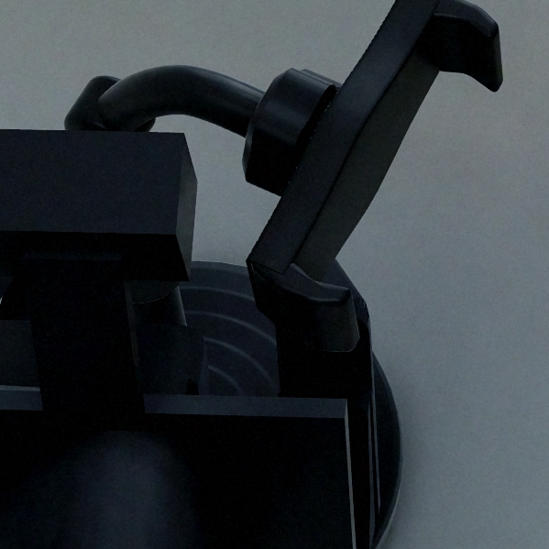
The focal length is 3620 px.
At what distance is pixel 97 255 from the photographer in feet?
2.34

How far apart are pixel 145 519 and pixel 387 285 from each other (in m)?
0.24

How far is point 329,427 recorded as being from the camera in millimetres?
760

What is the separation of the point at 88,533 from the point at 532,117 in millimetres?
293

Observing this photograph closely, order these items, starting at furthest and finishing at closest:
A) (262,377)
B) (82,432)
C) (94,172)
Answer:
(262,377) > (82,432) > (94,172)

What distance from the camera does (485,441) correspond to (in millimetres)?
950

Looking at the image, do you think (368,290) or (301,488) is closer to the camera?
(301,488)

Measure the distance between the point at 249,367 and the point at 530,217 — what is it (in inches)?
3.78

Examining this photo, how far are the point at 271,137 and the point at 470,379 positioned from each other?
227 millimetres

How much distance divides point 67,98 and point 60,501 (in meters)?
0.28

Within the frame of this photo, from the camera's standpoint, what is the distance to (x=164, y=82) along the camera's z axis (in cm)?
76.5

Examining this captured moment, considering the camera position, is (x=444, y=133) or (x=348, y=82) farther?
(x=444, y=133)

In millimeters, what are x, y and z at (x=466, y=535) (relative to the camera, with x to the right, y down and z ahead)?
(50, 67, 937)

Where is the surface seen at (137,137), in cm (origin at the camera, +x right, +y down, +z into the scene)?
(-2.7, -2.7, 71.8)

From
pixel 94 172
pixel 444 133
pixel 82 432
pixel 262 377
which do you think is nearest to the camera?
pixel 94 172

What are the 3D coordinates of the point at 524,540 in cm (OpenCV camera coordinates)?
(6.4, 6.8, 93.5)

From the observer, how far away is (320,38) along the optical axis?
1016 millimetres

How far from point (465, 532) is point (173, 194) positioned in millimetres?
250

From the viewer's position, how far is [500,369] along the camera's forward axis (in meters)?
0.96

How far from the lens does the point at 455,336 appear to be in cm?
96.6

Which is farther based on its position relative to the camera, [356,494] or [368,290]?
[368,290]

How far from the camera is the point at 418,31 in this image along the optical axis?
2.465ft

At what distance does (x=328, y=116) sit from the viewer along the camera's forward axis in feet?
2.43
